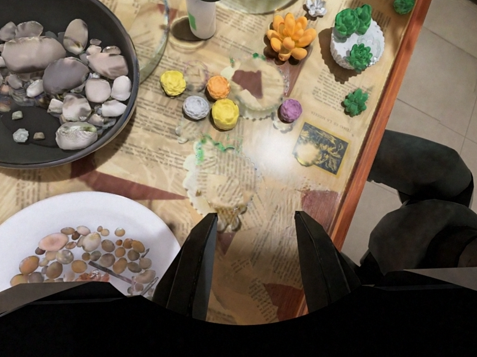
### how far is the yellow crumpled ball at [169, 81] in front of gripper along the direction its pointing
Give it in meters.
0.15 meters forward.

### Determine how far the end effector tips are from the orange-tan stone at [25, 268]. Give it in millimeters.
approx 224 millimeters

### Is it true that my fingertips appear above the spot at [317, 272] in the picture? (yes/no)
Yes.

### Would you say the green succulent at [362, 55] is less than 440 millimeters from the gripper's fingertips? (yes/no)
Yes.

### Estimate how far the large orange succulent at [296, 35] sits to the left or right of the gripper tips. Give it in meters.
From here, 0.04 meters right.

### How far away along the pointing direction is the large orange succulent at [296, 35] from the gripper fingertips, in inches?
The large orange succulent at [296, 35] is 8 inches ahead.

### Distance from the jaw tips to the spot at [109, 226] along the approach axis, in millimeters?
Around 58 millimeters forward.

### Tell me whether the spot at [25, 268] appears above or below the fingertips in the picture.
In the picture, the spot at [25, 268] is below the fingertips.

